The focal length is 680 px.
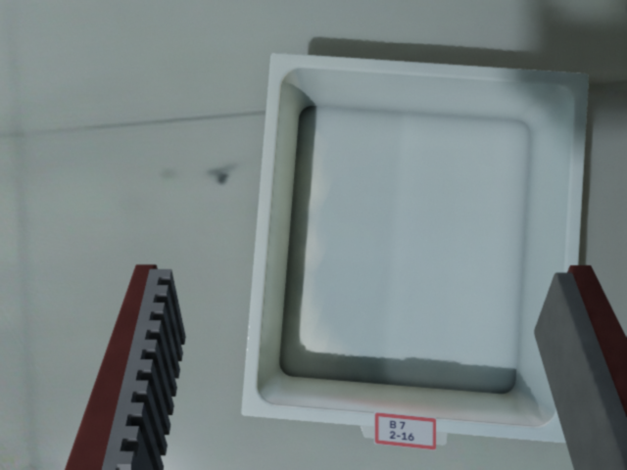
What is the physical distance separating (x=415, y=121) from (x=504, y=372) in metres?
0.241

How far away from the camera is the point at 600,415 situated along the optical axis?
0.105 metres

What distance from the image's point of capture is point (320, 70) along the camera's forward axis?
55.3cm

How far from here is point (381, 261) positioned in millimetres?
620

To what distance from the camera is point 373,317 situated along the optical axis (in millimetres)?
617

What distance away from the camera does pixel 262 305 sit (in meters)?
0.539

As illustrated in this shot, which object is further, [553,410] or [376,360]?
[376,360]

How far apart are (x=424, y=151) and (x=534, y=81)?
0.391 feet

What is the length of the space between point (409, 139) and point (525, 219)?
12.9cm

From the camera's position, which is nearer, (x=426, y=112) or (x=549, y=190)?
(x=549, y=190)

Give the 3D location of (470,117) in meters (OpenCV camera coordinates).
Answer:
(0.145, -0.109, 0.625)

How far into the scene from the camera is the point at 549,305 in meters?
0.128

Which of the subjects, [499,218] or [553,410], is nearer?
[553,410]

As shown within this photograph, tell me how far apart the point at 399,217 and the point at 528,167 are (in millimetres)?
127

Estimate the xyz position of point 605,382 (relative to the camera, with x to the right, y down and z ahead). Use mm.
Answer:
(46, 23, 107)

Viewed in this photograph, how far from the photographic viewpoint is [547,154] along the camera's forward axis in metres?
0.583

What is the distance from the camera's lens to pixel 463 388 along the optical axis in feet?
2.004
